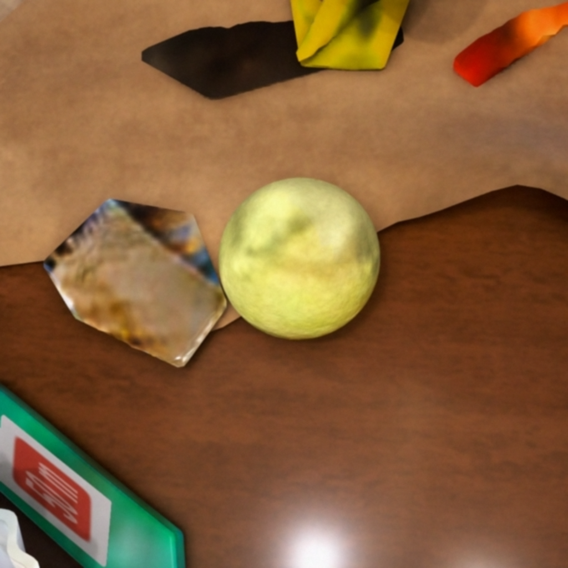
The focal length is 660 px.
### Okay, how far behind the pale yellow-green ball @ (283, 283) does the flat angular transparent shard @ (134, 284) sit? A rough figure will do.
6 cm

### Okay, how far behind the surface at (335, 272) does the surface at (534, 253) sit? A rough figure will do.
5 cm

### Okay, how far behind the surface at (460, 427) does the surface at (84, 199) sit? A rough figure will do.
5 cm

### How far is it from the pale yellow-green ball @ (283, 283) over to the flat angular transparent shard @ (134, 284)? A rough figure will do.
9 cm

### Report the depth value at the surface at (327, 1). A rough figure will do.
31 cm

